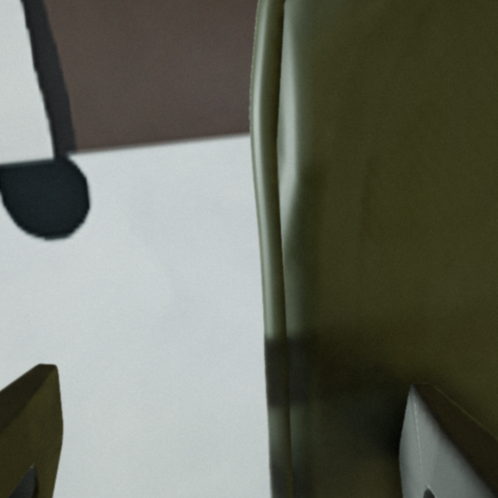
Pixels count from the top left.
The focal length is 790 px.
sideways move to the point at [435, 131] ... 1 in right.
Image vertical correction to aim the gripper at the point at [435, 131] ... Up.
